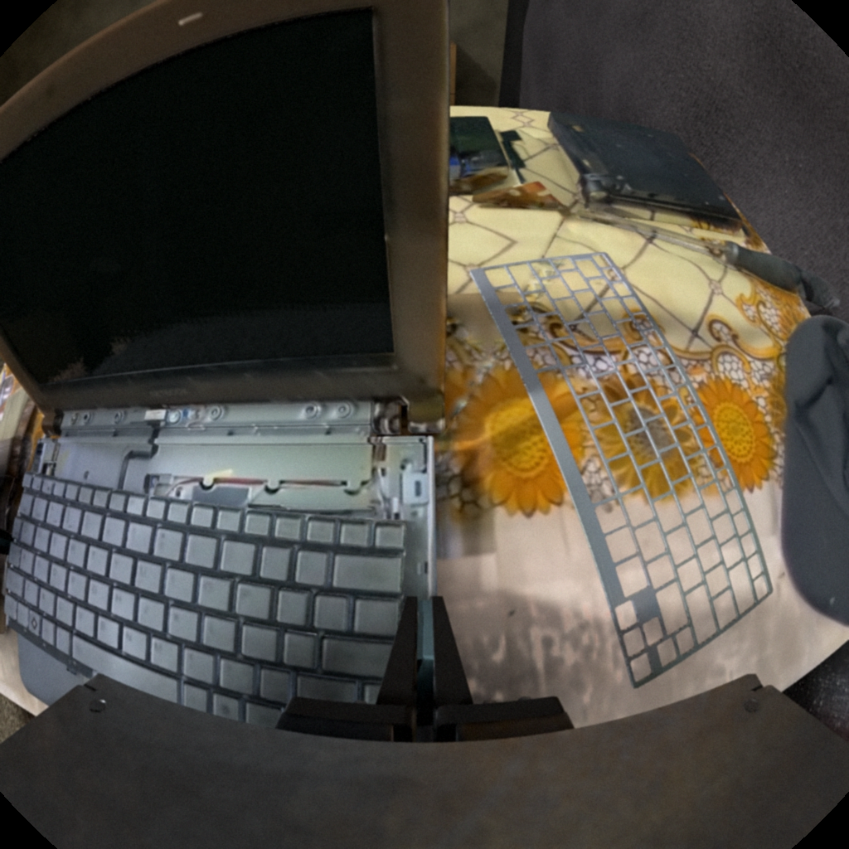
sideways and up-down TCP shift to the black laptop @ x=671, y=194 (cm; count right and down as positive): [23.0, -29.1]
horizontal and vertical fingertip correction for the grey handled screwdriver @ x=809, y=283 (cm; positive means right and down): [37.8, -21.6]
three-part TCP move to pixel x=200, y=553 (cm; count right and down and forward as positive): [-9.7, -2.2, 1.0]
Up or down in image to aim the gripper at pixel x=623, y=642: down
